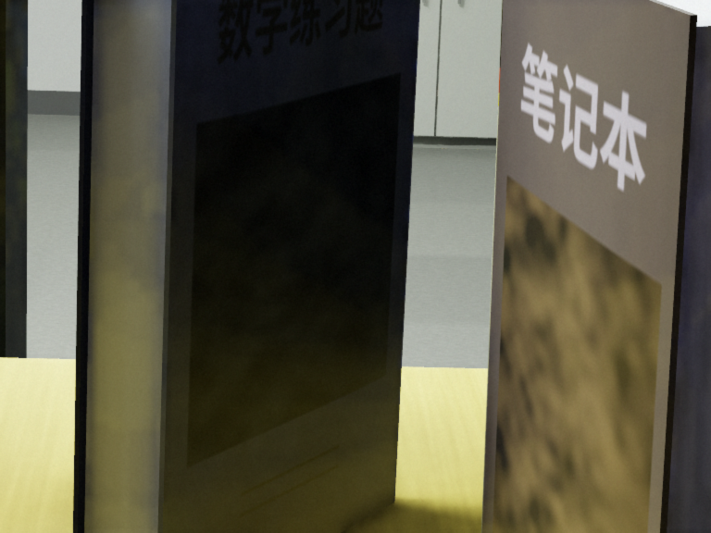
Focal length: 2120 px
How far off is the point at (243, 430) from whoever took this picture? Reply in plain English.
Maybe 75.4 cm.
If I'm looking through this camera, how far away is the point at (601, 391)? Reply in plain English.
Estimated at 58.3 cm.
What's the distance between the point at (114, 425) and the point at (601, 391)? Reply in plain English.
About 20.6 cm apart.
